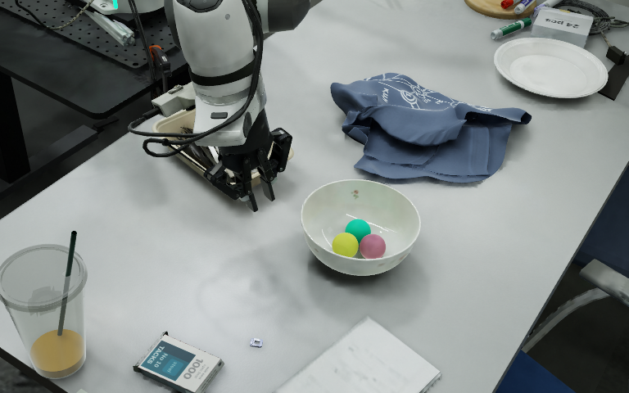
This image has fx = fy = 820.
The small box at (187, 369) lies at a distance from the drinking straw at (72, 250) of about 23 centimetres.
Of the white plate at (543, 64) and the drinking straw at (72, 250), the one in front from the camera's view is the drinking straw.
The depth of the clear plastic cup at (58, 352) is 101 centimetres.
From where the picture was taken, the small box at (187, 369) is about 105 centimetres away.
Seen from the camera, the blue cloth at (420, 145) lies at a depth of 143 centimetres.
